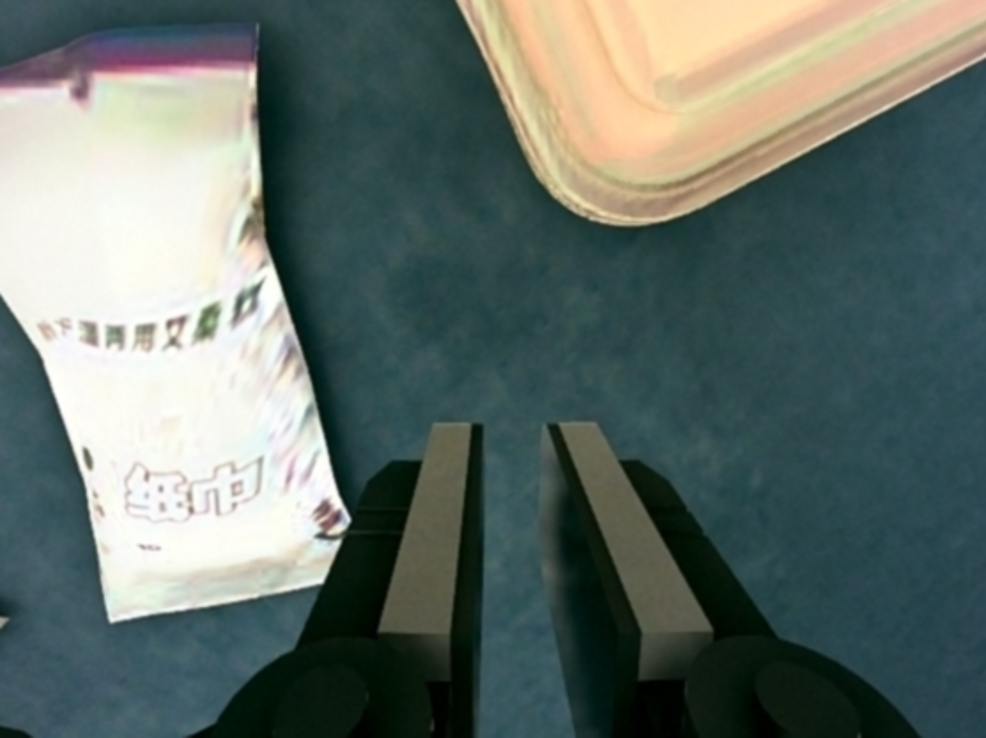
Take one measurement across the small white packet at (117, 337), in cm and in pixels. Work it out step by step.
Actual span ≈ 21.7 cm
Opposite edges: (63, 46), (168, 612)
Apparent span = sqrt((168 - 63)^2 + (612 - 46)^2) = 576 px
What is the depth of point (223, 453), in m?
0.192
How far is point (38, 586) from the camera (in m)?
0.234
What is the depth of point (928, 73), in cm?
15.9
